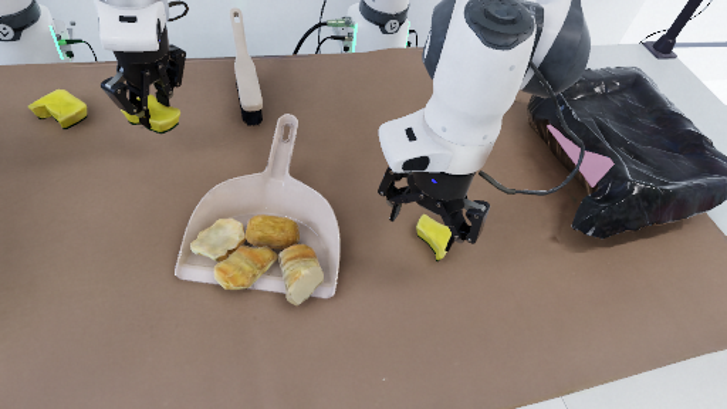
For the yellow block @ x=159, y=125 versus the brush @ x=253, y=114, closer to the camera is the yellow block.
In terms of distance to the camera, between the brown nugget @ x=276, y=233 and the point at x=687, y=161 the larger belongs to the point at x=687, y=161.
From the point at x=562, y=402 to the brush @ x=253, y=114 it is 68 cm.
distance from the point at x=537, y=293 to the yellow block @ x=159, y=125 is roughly 64 cm
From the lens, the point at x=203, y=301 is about 69 cm away.
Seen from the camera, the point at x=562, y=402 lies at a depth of 67 cm.
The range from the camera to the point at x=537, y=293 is 78 cm.
